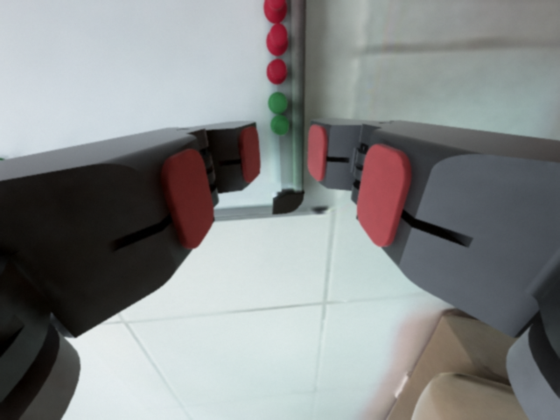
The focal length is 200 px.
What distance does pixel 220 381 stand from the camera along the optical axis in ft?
1.367

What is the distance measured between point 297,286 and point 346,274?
7.4cm

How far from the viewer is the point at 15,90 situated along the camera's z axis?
0.147 meters

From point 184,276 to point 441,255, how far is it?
0.288 metres

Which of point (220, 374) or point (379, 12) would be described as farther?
point (220, 374)

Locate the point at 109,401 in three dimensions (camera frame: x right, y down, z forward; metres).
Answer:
(-0.365, 0.410, 0.429)

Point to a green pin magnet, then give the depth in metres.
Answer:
(276, 125), 0.149 metres

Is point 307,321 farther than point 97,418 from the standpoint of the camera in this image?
No

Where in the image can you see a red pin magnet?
(280,39)

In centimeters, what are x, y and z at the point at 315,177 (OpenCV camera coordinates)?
(2.4, -2.3, 13.7)

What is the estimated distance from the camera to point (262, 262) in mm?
268

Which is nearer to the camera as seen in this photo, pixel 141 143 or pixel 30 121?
pixel 141 143

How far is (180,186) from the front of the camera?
6.4 centimetres

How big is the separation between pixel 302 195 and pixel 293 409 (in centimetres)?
61.0

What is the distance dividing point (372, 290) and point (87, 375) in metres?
0.542

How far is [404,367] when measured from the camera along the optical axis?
1.420 ft

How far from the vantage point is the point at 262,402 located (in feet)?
1.559

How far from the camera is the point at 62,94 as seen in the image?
15.0 centimetres

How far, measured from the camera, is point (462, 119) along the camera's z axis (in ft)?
0.639
